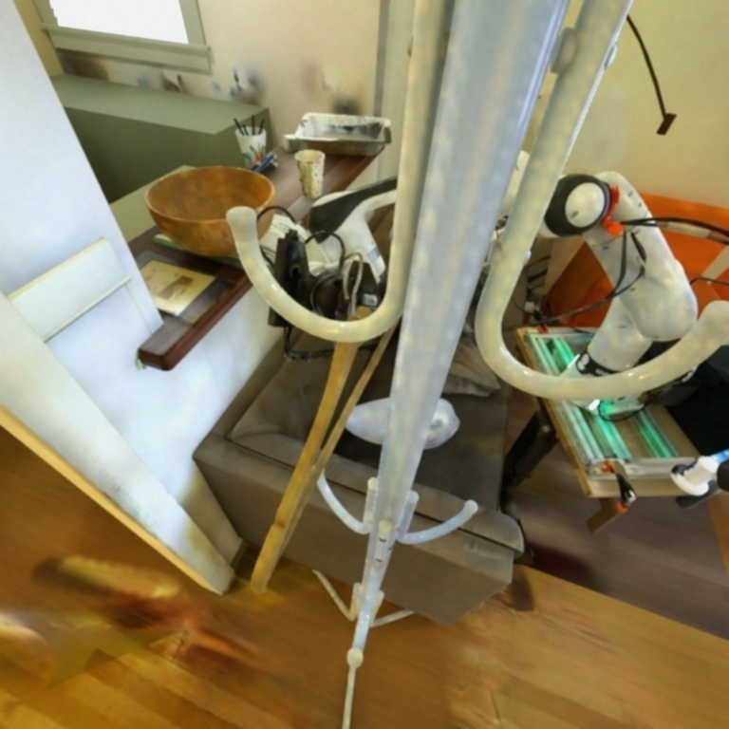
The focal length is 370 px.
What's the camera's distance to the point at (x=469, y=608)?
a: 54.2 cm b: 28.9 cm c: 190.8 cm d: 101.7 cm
d: 101.7 cm
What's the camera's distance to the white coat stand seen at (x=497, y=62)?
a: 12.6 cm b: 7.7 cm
a: 12.6 cm
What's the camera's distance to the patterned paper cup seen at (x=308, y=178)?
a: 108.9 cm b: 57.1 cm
a: 108.9 cm
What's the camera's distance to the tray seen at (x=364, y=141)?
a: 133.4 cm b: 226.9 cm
a: 133.4 cm
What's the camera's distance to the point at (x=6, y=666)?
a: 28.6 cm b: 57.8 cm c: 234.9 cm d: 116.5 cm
d: 116.5 cm
